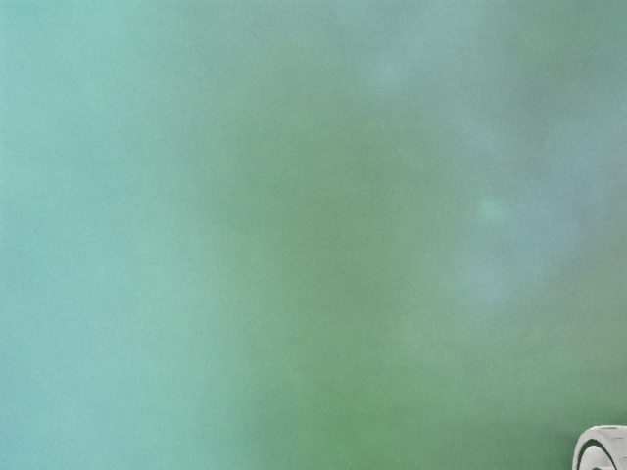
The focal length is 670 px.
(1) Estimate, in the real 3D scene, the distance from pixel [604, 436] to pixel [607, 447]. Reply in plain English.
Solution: The Euclidean distance from pixel [604, 436] to pixel [607, 447] measures 0.011 m.
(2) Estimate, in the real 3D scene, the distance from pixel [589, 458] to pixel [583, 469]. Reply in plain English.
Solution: The Euclidean distance from pixel [589, 458] to pixel [583, 469] measures 0.015 m.
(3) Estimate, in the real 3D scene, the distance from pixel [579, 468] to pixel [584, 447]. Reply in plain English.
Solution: The Euclidean distance from pixel [579, 468] to pixel [584, 447] measures 0.028 m.
